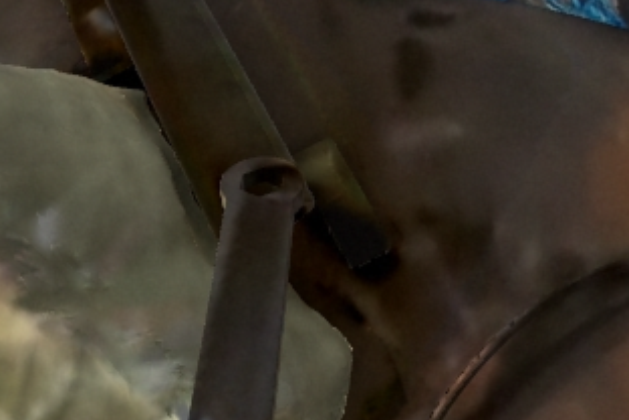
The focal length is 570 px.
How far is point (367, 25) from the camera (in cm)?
29.5
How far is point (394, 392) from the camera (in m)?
0.247
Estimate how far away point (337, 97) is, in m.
0.286
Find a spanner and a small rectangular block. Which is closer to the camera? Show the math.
Spanner: pixel (240, 336), depth ≈ 14.4 cm
Small rectangular block: pixel (337, 184), depth ≈ 26.4 cm
Comparison: 14.4 < 26.4
Answer: spanner
